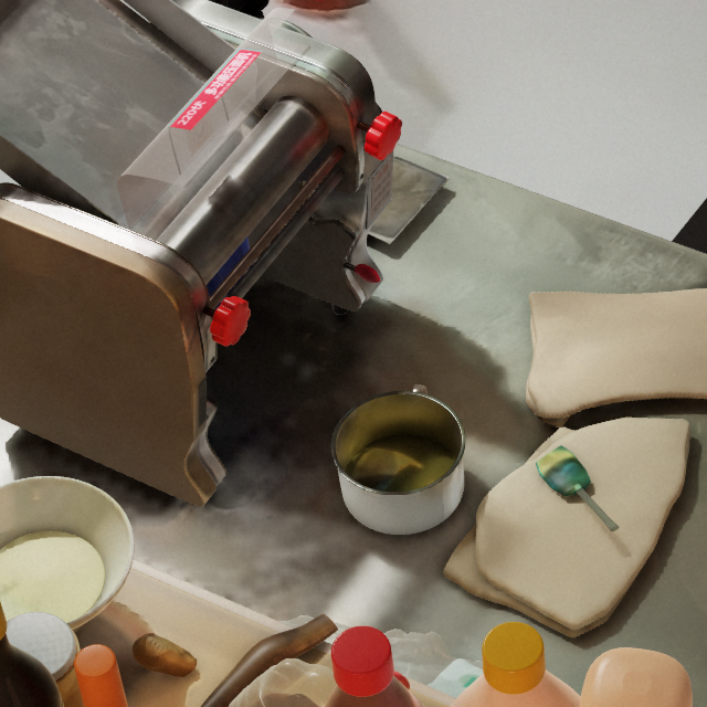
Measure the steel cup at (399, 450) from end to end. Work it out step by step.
Physical span ≈ 14.6 cm
Opposite edges: (385, 392), (420, 531)
Span in pixels = √((420 - 385)² + (531 - 392)²) = 143 px
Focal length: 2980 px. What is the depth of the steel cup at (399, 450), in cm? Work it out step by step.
Distance = focal length · physical span / span in pixels = 2980 · 14.6 / 143 = 304.3 cm
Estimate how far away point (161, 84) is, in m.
2.931
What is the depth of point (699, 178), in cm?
436.2
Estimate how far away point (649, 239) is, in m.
3.218
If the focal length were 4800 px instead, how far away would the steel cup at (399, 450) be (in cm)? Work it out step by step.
Distance = focal length · physical span / span in pixels = 4800 · 14.6 / 143 = 490.1 cm
